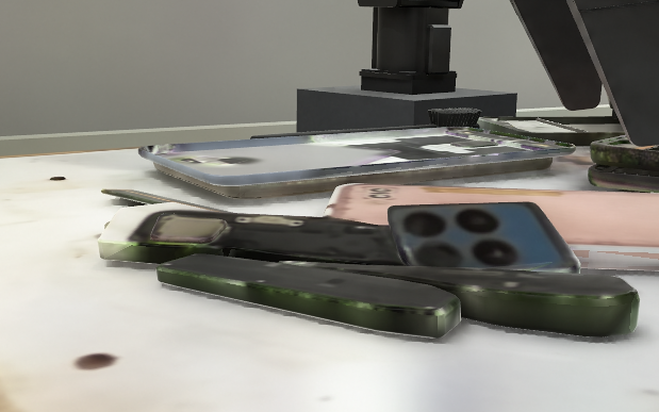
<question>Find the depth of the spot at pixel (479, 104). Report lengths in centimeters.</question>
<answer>77.5</answer>
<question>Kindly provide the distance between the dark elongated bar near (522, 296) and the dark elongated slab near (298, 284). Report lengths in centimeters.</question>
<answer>4.6</answer>
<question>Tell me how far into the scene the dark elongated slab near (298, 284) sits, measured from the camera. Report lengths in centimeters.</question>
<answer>19.0</answer>
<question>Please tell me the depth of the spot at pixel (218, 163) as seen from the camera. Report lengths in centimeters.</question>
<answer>33.5</answer>
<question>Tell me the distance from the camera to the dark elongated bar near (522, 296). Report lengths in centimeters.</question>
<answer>17.8</answer>
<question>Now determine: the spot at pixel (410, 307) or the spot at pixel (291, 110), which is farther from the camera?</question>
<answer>spot at pixel (291, 110)</answer>
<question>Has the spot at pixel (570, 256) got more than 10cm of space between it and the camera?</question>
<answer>Yes.</answer>
